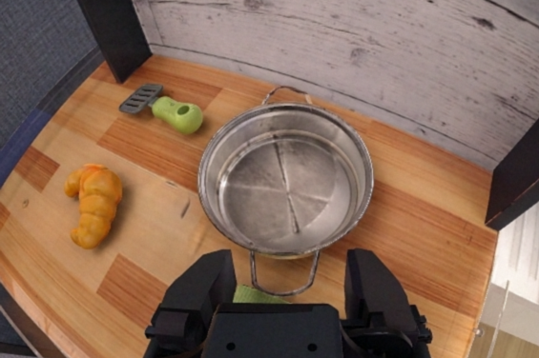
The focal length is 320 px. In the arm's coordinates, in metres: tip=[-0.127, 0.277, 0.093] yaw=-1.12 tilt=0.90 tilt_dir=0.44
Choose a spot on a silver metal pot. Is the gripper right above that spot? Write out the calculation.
Silver metal pot: pixel (315, 172)
Going straight down, the gripper lands at: (291, 284)
Error right in the picture ≈ 0.014 m
Error up in the picture ≈ 0.071 m
Picture right, in the arm's axes = (cos(yaw), sin(yaw)) = (cos(-1.12), sin(-1.12)) = (0.436, -0.900)
Picture up, in the arm's axes = (-sin(yaw), cos(yaw)) = (0.900, 0.436)
Move = error right · picture right + error up · picture up = 0.014 · (0.436, -0.900) + 0.071 · (0.900, 0.436) = (0.070, 0.018) m
Goal = tip + move = (-0.127, 0.277) + (0.070, 0.018) = (-0.057, 0.295) m
Distance to move = √(0.070² + 0.018²) = 0.072 m
Lined up (within 0.02 m)? 0.072 ≥ 0.02, so no
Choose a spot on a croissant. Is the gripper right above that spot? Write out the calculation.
Croissant: pixel (94, 191)
Going straight down, the gripper lands at: (291, 284)
Error right in the picture ≈ -0.123 m
Error up in the picture ≈ 0.047 m
Picture right, in the arm's axes = (cos(yaw), sin(yaw)) = (cos(-1.12), sin(-1.12)) = (0.436, -0.900)
Picture up, in the arm's axes = (-sin(yaw), cos(yaw)) = (0.900, 0.436)
Move = error right · picture right + error up · picture up = -0.123 · (0.436, -0.900) + 0.047 · (0.900, 0.436) = (-0.011, 0.131) m
Goal = tip + move = (-0.127, 0.277) + (-0.011, 0.131) = (-0.138, 0.408) m
Distance to move = √((-0.011)² + 0.131²) = 0.131 m
Lined up (within 0.02 m)? 0.131 ≥ 0.02, so no
